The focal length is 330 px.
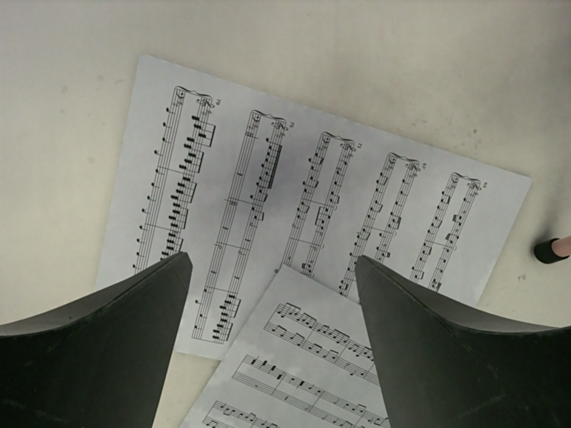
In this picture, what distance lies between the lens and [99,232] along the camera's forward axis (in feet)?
0.790

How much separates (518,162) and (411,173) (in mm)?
87

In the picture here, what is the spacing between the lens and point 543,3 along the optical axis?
231 millimetres

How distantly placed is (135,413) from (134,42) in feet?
0.701

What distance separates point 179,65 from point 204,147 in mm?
55

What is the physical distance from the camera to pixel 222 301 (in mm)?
258

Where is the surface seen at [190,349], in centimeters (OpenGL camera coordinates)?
(-7.6, -10.9, -26.5)

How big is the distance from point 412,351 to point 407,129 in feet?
0.612

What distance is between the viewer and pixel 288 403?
0.283 meters

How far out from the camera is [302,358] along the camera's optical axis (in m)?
0.273

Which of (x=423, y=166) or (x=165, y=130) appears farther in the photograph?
(x=423, y=166)

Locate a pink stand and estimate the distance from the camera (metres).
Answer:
(548, 247), 0.255 metres

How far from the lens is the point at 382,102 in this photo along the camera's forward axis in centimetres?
23.7

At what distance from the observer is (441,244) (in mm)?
263

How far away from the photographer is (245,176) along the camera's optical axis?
9.38 inches

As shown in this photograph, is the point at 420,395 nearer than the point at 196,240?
Yes

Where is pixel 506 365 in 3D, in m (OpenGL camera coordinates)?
(0.037, -0.026, -0.056)

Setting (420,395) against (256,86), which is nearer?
(420,395)
